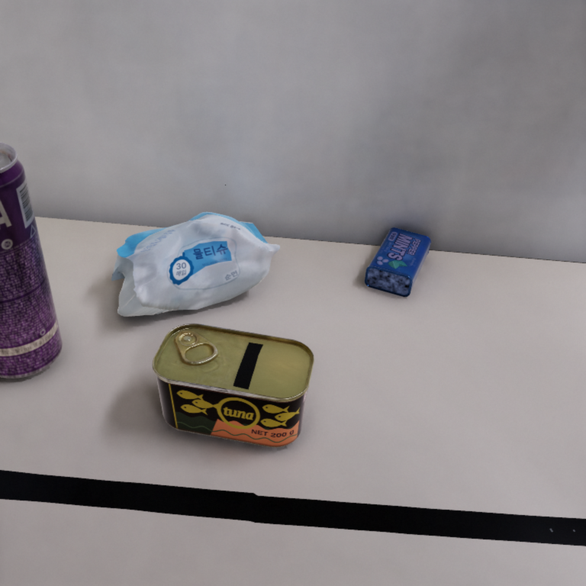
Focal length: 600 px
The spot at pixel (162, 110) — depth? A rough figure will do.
0.53 m.

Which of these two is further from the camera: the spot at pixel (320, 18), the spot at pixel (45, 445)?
The spot at pixel (320, 18).

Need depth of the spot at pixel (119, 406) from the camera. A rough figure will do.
0.41 m.

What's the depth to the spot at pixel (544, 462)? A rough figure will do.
0.39 m.

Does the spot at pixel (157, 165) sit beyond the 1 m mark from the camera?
No.

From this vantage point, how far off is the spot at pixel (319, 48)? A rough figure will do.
0.49 m.

